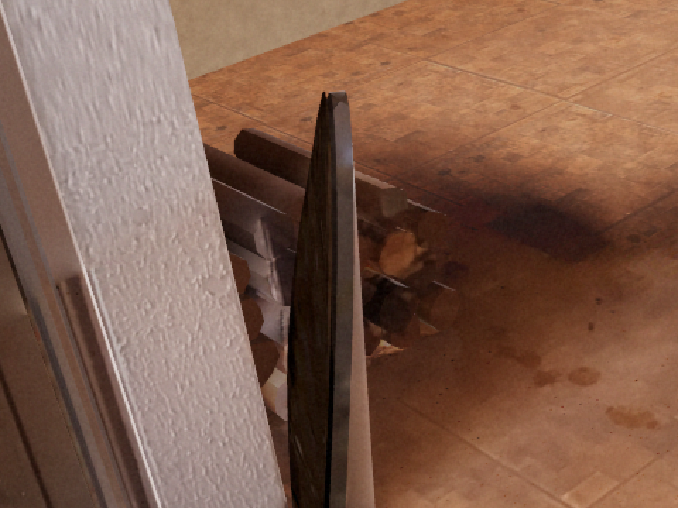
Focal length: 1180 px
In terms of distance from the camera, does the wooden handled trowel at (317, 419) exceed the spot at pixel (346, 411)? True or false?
true
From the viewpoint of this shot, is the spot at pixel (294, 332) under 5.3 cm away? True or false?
false
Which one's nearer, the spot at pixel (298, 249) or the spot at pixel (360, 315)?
the spot at pixel (360, 315)
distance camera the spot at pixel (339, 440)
8.5 cm
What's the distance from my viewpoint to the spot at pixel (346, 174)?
8.6 cm
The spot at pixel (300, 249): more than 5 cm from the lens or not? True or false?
true
